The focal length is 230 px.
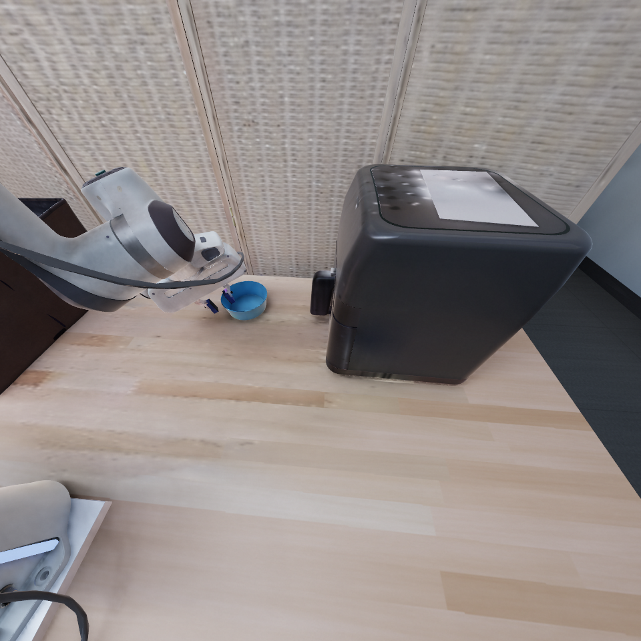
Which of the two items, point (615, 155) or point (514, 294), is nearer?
point (514, 294)

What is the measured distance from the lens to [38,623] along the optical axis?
25.6 cm

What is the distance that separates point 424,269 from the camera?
27.6 centimetres

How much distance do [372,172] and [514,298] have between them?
29.4cm

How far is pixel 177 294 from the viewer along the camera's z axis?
18.55 inches

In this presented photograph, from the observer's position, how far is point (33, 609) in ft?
0.849

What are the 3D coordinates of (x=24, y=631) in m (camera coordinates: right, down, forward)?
(-0.335, 0.353, 0.252)

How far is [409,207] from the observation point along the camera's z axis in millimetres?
298

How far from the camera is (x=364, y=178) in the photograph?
37.6cm

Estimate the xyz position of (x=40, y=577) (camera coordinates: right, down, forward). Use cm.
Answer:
(-34.3, 31.4, 27.3)

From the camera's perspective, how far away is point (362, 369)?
0.456 metres

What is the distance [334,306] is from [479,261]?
0.193 meters

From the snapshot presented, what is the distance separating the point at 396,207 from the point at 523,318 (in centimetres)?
23.0

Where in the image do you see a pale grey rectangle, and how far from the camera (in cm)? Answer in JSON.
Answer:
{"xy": [489, 200], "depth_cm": 31.3}

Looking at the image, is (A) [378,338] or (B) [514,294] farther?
(A) [378,338]

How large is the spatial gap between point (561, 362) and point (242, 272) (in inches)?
76.65

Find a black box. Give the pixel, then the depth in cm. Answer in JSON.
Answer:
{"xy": [398, 253], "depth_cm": 26.4}

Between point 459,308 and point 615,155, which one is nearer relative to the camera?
point 459,308

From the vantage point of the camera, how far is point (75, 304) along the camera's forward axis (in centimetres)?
28.4
